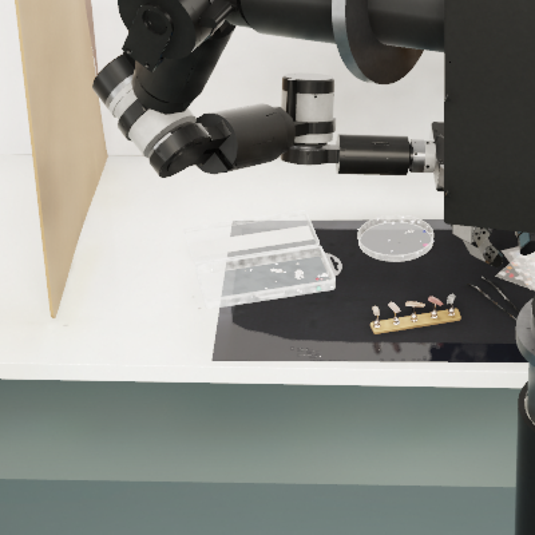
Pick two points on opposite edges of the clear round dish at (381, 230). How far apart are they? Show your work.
True span: about 10.3 cm
Edges: (358, 242), (433, 233)
Apparent span = sqrt((433 - 358)^2 + (242 - 233)^2) = 76 px
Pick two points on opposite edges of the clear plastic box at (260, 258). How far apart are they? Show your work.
True span: about 16.9 cm
Edges: (195, 268), (322, 249)
Apparent span = sqrt((322 - 195)^2 + (268 - 249)^2) = 128 px
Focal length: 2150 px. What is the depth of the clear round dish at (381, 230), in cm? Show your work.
Distance from the camera = focal length * true span / apparent span = 2150 * 10.3 / 76 = 291.4 cm
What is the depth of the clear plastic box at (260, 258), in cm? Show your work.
Distance from the camera = focal length * true span / apparent span = 2150 * 16.9 / 128 = 283.9 cm
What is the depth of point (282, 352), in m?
2.656
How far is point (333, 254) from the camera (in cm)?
284.0
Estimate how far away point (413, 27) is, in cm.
201.4
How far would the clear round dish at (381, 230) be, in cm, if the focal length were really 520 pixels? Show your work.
Distance from the camera = focal length * true span / apparent span = 520 * 10.3 / 76 = 70.5 cm
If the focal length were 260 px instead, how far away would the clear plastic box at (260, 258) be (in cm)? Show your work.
Distance from the camera = focal length * true span / apparent span = 260 * 16.9 / 128 = 34.3 cm
